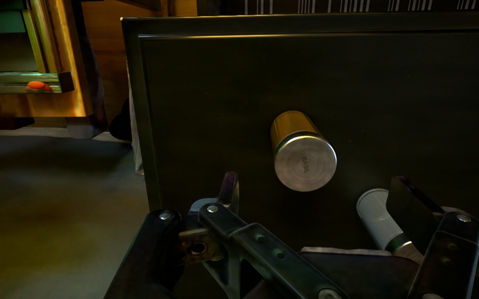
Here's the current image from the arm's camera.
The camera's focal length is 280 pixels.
jaw alignment to the surface at column 162, row 87 - 13 centimetres left; 4 centimetres up
jaw alignment to the surface at column 451, row 181 - 18 centimetres right; 6 centimetres down
required lateral move for the surface at column 342, row 160 - right
